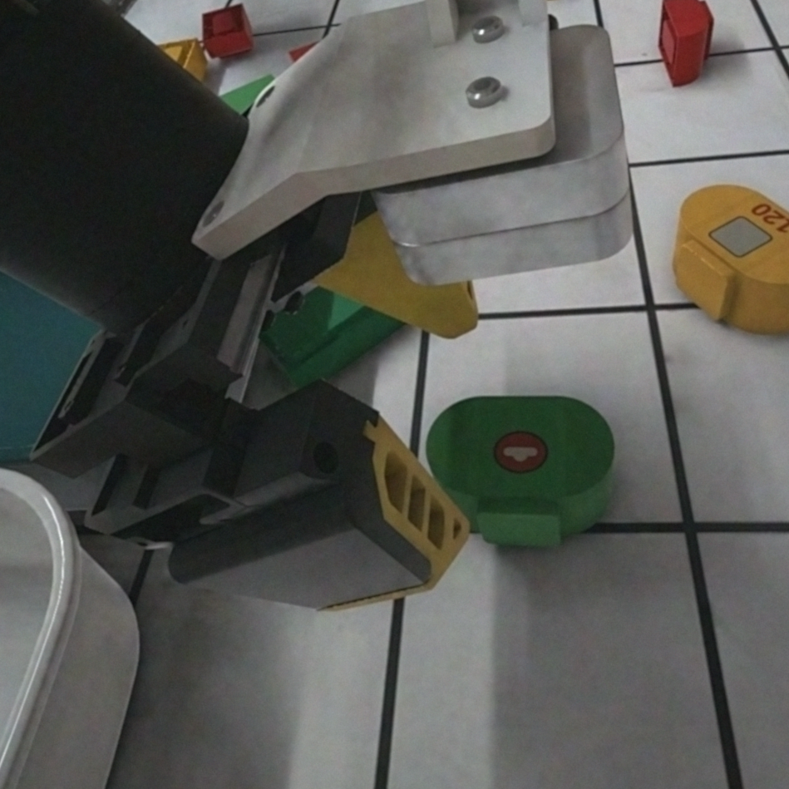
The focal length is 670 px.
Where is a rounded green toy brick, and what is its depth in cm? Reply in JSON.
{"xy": [552, 468], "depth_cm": 21.9}
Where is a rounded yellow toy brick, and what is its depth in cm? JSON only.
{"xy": [750, 291], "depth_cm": 26.3}
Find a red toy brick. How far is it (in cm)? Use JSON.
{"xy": [681, 56], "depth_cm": 38.2}
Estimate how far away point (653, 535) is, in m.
0.232
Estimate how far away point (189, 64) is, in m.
0.464
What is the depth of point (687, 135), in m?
0.367
